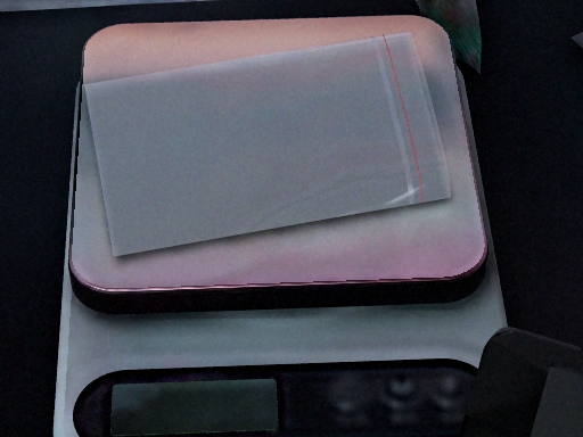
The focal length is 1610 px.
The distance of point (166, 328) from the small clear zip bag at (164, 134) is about 6.8 centimeters.
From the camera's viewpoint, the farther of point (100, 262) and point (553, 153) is point (553, 153).
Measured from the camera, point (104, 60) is 54.7 centimeters away.
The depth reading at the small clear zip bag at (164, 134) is 51.9 centimeters.
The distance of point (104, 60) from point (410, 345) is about 14.9 centimeters.
